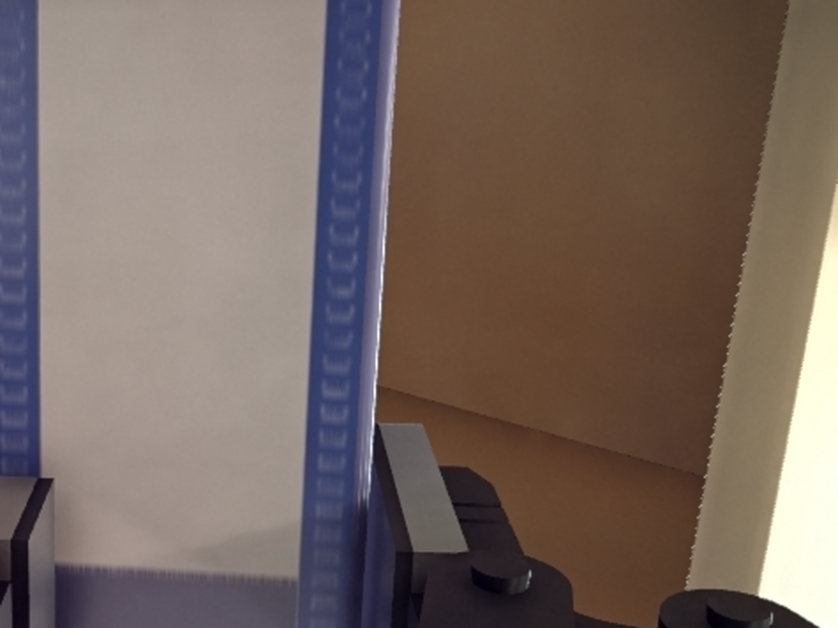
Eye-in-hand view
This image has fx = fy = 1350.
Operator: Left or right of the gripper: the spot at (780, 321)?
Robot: right
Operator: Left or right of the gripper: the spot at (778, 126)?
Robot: right
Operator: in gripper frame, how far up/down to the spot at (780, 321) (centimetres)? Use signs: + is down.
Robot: 2.4
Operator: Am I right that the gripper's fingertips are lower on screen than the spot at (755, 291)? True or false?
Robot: true
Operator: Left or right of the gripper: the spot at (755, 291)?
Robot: right
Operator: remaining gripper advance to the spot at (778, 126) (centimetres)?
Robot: 16.9
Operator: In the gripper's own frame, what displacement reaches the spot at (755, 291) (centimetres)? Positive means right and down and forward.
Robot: (12.3, 1.8, 16.9)
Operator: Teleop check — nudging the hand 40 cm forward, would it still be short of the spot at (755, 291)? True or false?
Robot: false
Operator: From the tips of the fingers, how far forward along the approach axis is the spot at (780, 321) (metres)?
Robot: 0.166
